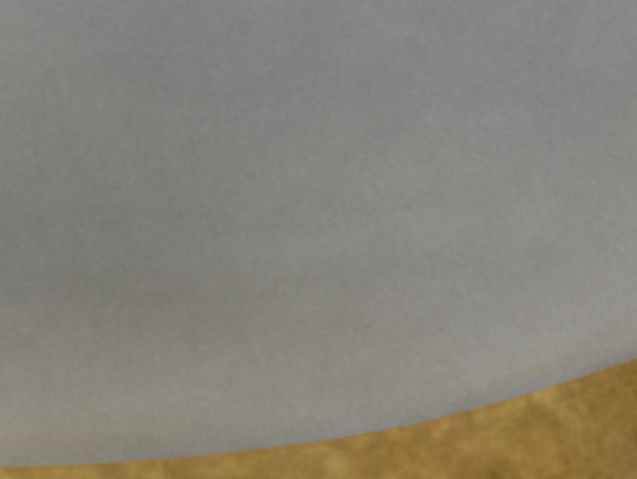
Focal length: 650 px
camera range to the spot at pixel (622, 464): 9 inches
camera range to the spot at pixel (430, 425): 9 inches
depth reading for the spot at pixel (145, 98): 3 inches
distance from the spot at pixel (224, 459) to the spot at pixel (430, 425): 3 inches
shallower of the spot at pixel (570, 464) and the spot at pixel (41, 37): the spot at pixel (41, 37)
spatial distance the spot at pixel (482, 355) to the spot at pixel (570, 464): 3 inches
